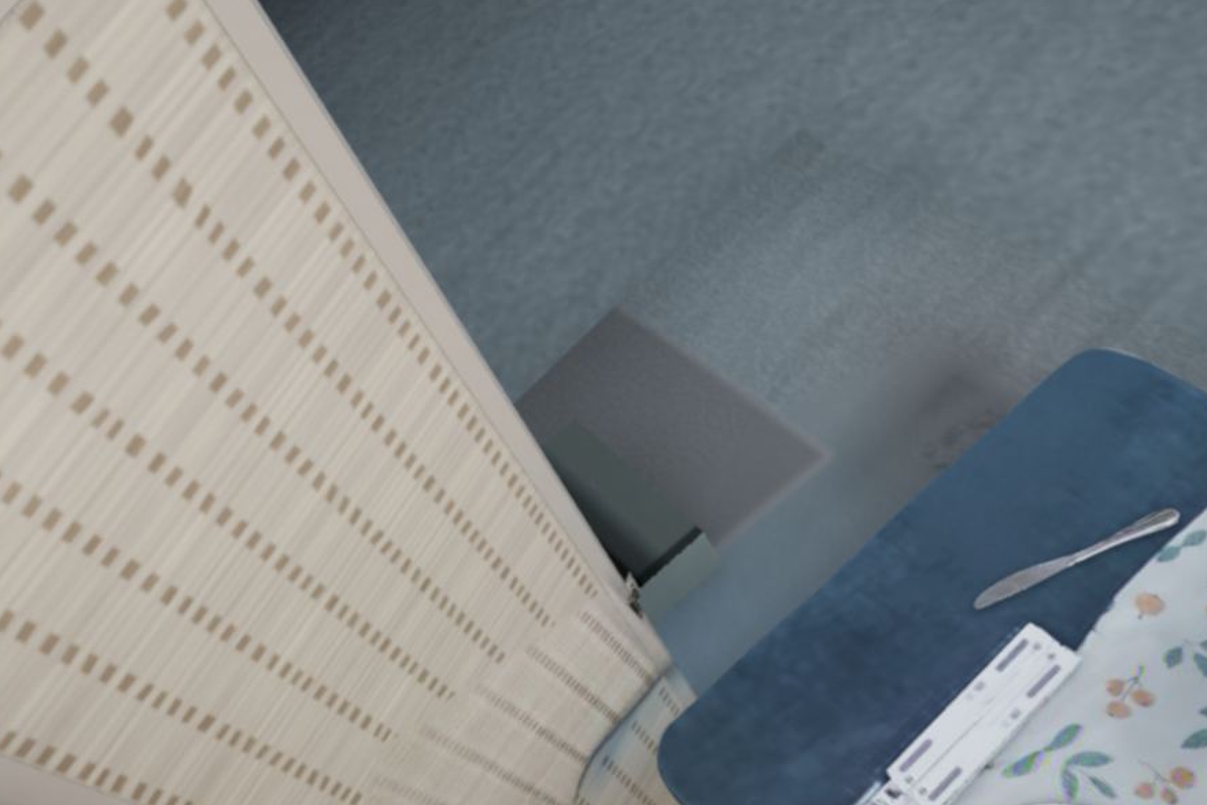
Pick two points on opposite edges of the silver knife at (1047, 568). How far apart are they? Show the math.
Physical span ≈ 22.2 cm
Opposite edges: (976, 599), (1177, 512)
Apparent span = √((1177 - 976)² + (599 - 512)²) = 219 px
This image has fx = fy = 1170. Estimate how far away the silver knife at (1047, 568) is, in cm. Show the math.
Depth = focal length × physical span / apparent span = 1170 × 22.2 / 219 = 118.6 cm
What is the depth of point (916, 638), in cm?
125.9
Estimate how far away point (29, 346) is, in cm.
69.1
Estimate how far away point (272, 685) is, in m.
0.957
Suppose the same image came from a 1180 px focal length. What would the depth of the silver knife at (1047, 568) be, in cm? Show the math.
Depth = focal length × physical span / apparent span = 1180 × 22.2 / 219 = 119.6 cm
